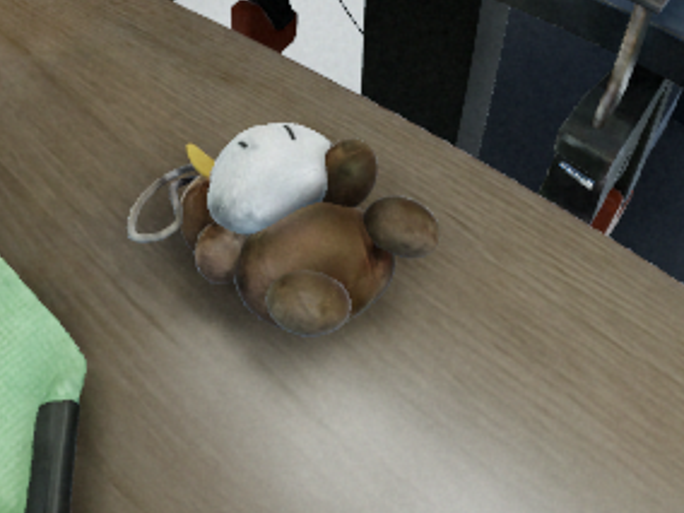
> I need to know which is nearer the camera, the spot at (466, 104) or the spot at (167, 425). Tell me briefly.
The closer one is the spot at (167, 425).
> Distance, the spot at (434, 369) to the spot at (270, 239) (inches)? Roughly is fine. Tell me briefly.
Around 2 inches.
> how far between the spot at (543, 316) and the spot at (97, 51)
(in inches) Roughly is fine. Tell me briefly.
I get 8 inches.
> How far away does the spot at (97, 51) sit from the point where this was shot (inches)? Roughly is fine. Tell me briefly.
Its depth is about 9 inches.
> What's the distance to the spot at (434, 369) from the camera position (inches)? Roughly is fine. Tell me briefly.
The depth is 6 inches.
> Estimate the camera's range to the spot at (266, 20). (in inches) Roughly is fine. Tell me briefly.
16 inches or so.
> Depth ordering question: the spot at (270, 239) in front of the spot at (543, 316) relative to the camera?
yes
